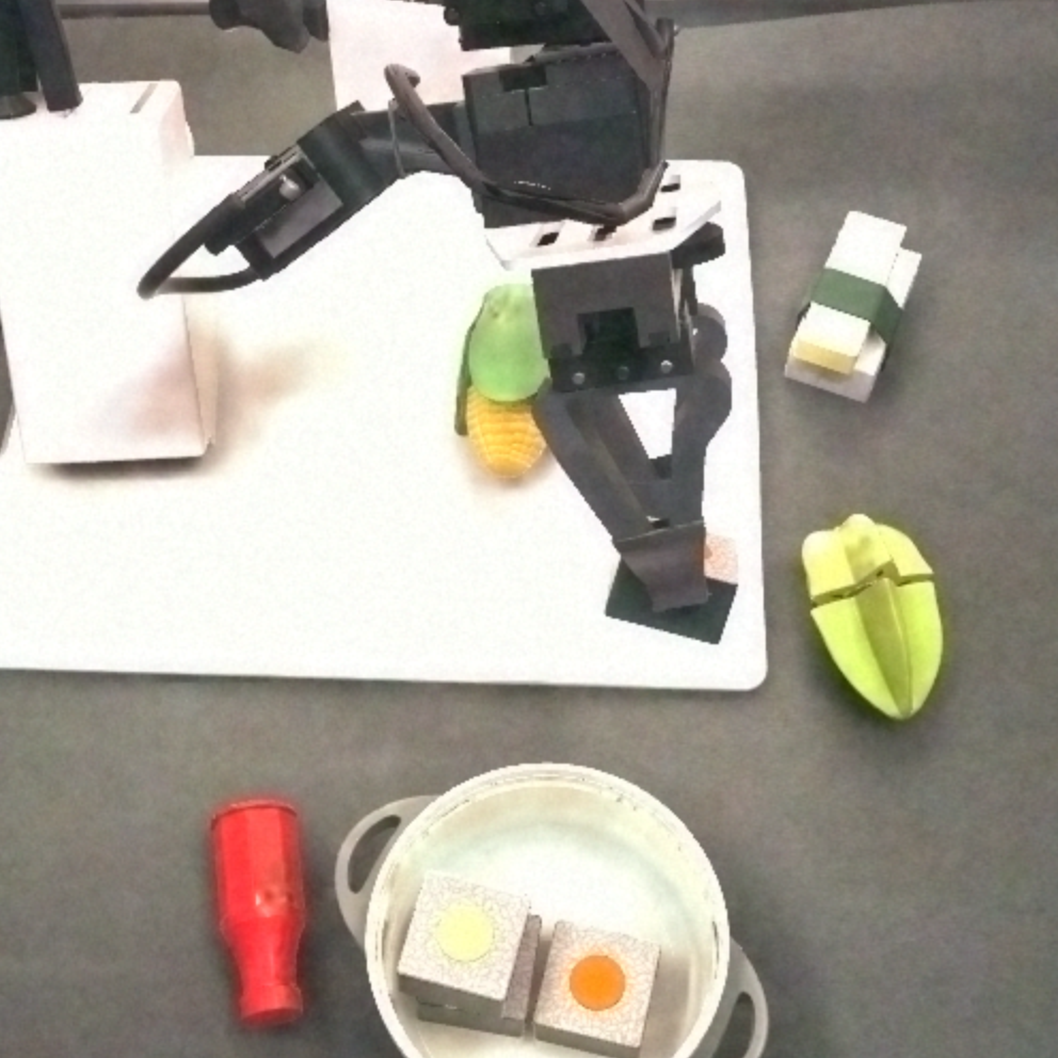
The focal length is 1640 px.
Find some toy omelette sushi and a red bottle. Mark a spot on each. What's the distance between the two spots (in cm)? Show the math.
Toy omelette sushi: pixel (862, 271), depth ≈ 69.3 cm
Red bottle: pixel (254, 920), depth ≈ 55.5 cm
Difference across the image ≈ 33.5 cm
Depth difference = 69.3 - 55.5 = 13.8 cm
Distance = sqrt(difference across the image^2 + depth difference^2) = sqrt(33.5^2 + 13.8^2) = 36.2 cm
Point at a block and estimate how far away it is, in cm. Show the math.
Pixel: (602, 1005)
Opposite edges: (582, 1051), (610, 932)
Span in the image = sqrt((610 - 582)^2 + (1051 - 932)^2) = 122 px
True span ≈ 4.0 cm
Depth = focal length * true span / span in the image = 1640 * 4.0 / 122 = 53.8 cm
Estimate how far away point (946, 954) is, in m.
0.578
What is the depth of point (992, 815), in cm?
60.4
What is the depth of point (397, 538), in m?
0.660
